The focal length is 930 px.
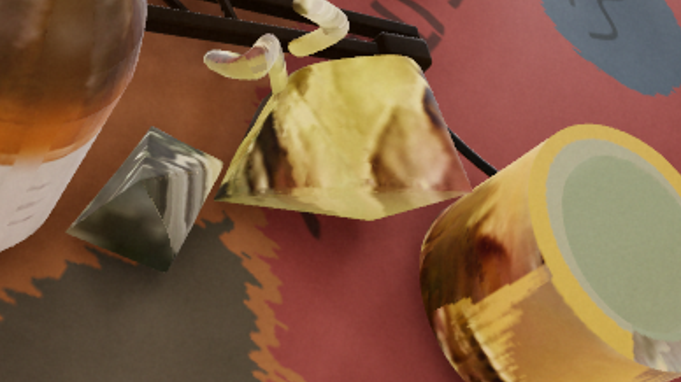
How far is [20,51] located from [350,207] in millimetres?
123

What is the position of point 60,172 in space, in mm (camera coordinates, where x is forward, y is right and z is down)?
(192, -58, -4)

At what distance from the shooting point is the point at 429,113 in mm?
253

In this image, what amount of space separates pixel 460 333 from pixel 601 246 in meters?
0.066

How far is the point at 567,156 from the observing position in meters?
0.259

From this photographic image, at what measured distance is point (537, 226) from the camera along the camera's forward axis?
0.239 m

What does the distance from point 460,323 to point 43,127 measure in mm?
137

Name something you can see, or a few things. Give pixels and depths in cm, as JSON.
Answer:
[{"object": "small faceted pyramid", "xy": [137, 200], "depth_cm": 21.3}, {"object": "black wire rack", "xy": [174, 16], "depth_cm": 25.3}, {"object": "yellow bag", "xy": [358, 160], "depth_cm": 24.5}, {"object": "yellow tape roll", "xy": [581, 260], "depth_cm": 30.7}]

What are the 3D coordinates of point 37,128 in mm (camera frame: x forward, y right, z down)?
(168, -55, -11)

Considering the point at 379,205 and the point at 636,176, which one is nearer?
the point at 379,205

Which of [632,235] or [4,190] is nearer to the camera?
[4,190]

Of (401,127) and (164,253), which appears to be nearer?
(164,253)

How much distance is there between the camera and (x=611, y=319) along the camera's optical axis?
9.33 inches

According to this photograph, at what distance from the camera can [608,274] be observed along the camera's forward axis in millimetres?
300

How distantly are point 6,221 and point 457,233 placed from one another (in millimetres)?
127

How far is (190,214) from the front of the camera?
23.1 centimetres

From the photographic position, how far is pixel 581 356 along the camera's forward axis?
0.239 m

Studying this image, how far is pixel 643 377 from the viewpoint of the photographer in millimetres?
242
